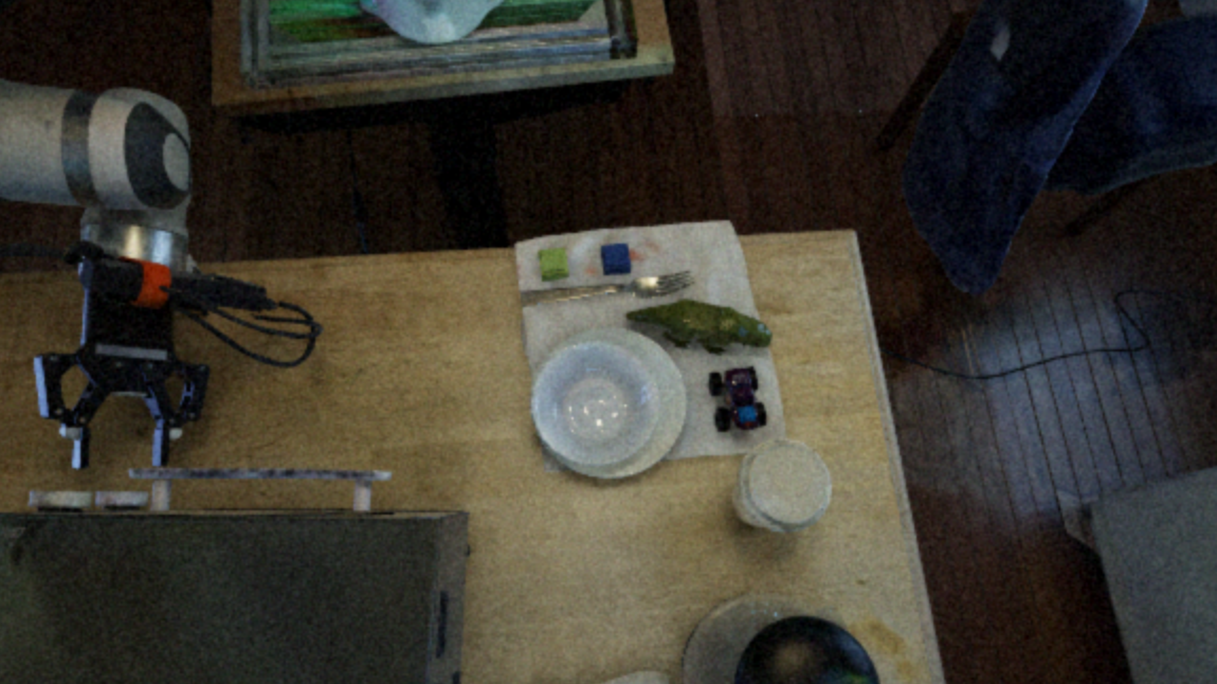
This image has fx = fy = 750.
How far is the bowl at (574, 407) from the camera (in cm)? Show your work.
Physical size ≈ 13.8 cm
Edge pixels: (531, 403), (660, 403)
Size in the image = 660 - 531 = 129 px
Depth = focal length * physical size / size in the image = 750 * 13.8 / 129 = 80.2 cm
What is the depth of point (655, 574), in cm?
79.6
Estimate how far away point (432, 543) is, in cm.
59.4
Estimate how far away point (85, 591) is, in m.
0.569
